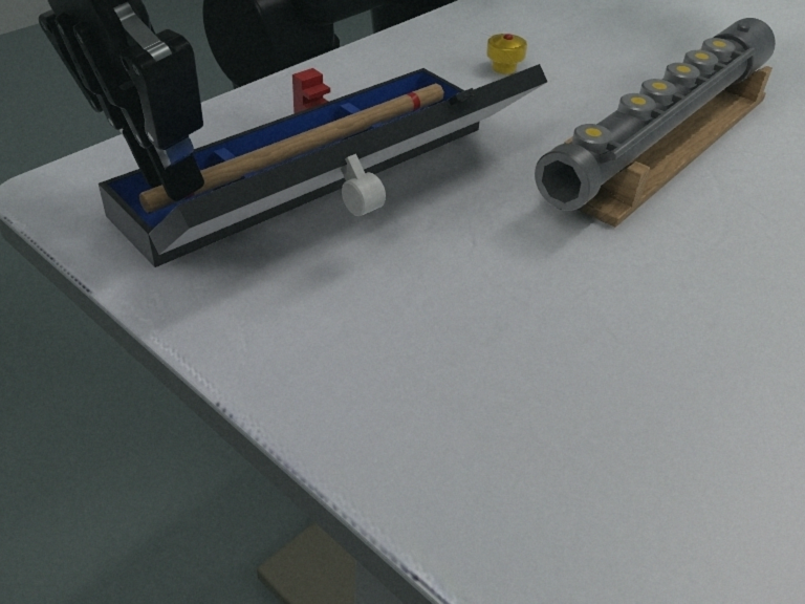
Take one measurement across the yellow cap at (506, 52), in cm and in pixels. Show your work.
Real span ≈ 3.1 cm
Opposite edges: (506, 33), (506, 74)
Span in pixels = 74 − 33 = 41 px
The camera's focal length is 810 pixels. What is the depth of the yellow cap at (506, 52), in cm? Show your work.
Distance = focal length × real span ÷ span in pixels = 810 × 3.1 ÷ 41 = 61.2 cm
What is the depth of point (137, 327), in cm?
41.8
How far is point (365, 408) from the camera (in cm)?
38.2
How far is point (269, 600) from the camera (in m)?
1.14
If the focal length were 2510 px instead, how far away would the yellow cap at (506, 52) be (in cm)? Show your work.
Distance = focal length × real span ÷ span in pixels = 2510 × 3.1 ÷ 41 = 189.8 cm
